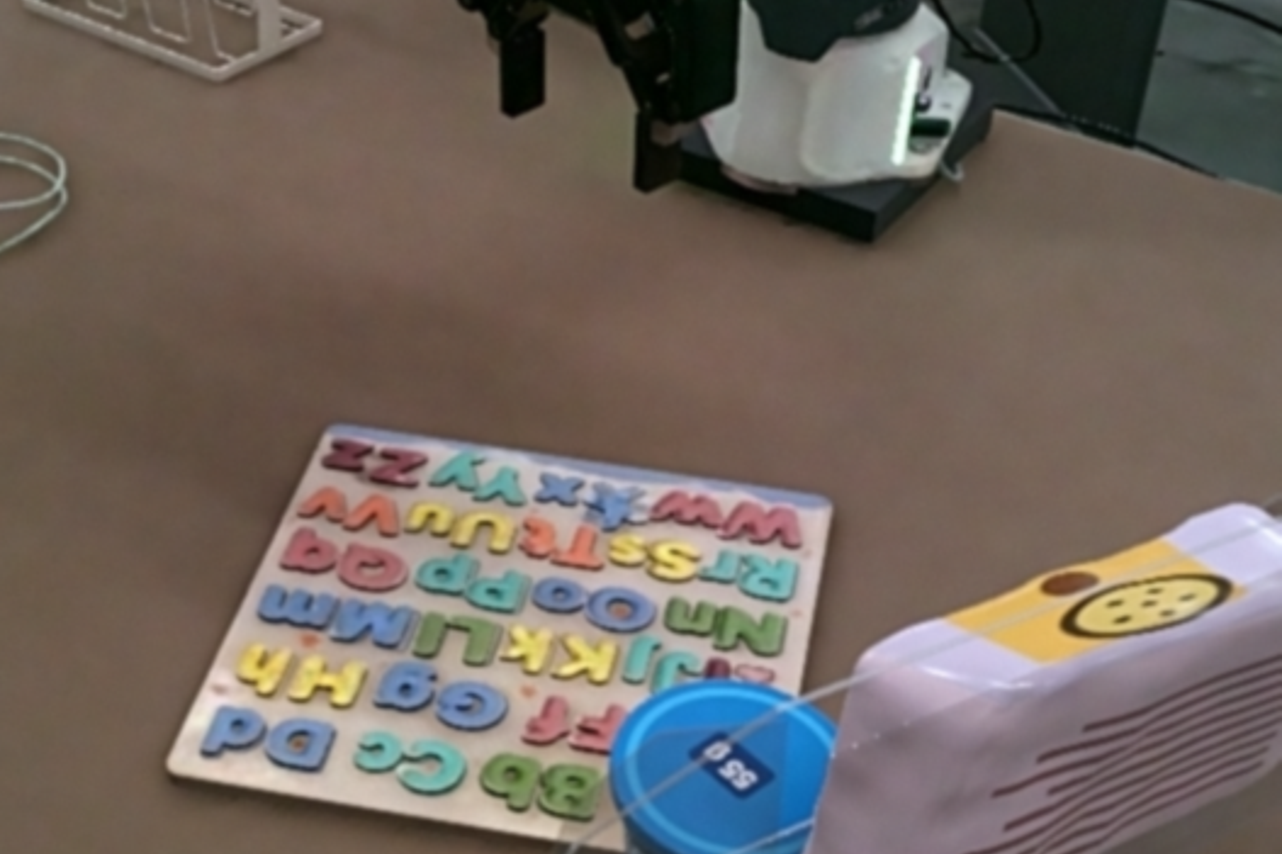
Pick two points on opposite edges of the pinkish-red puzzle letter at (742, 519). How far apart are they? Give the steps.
True size ≈ 8.4 cm
Edges: (652, 507), (800, 528)
Size in the image = √((800 - 652)² + (528 - 507)²) = 149 px
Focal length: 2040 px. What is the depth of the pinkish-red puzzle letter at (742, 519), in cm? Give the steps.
Distance = focal length × true size / size in the image = 2040 × 8.4 / 149 = 115.0 cm
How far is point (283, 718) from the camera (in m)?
1.01
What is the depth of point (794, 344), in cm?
132.5
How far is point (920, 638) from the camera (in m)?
0.66
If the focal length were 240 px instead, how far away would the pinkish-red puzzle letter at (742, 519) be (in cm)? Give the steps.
Distance = focal length × true size / size in the image = 240 × 8.4 / 149 = 13.5 cm
